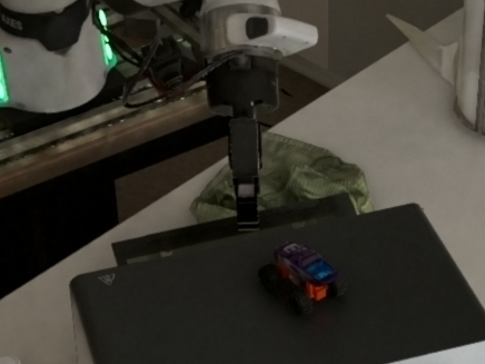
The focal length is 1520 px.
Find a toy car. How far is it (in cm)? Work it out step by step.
Position in the image: (333, 282)
Endpoints: (287, 298), (321, 257)
Size in the image = sqrt((321 - 287)**2 + (298 - 257)**2) = 53 px
Physical size ~ 4.9 cm
Distance = focal length * physical size / size in the image = 1520 * 4.9 / 53 = 140.5 cm
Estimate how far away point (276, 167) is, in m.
1.882
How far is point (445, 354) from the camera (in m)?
1.338
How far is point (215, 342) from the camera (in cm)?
135.6
